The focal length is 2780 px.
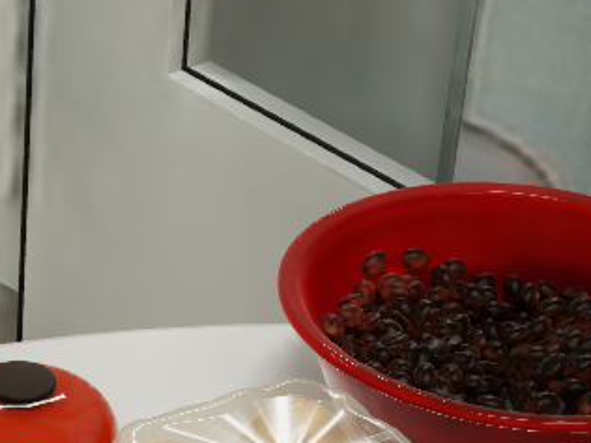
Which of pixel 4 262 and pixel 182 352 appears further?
pixel 4 262

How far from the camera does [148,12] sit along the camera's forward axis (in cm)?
210.8

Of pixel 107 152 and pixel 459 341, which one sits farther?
pixel 107 152

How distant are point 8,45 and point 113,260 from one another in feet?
0.834

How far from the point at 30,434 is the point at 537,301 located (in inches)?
8.41

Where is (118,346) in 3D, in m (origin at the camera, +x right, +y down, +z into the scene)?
(-0.062, 0.044, 0.980)

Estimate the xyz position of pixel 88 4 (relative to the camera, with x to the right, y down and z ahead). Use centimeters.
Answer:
(-16.1, -16.9, 216.1)

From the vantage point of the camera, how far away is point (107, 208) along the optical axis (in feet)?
7.269

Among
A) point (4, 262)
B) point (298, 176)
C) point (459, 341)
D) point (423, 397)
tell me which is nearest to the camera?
point (423, 397)

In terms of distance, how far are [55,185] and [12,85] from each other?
16.3 centimetres

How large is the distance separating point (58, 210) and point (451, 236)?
4.284ft

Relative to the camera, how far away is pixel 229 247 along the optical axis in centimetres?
211.3

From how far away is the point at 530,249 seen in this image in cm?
98.7

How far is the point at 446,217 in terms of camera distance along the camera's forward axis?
983 mm

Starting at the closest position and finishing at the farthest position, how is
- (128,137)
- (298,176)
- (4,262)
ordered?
1. (298,176)
2. (128,137)
3. (4,262)

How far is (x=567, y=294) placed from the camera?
0.981 meters

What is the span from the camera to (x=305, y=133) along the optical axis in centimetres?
203.7

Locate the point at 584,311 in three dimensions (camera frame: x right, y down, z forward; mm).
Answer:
(101, 31, 971)

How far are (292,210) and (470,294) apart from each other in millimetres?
1078

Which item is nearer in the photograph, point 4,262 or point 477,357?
point 477,357

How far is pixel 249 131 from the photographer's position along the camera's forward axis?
81.00 inches

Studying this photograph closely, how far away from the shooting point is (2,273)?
8.131 ft

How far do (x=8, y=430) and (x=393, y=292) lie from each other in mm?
164
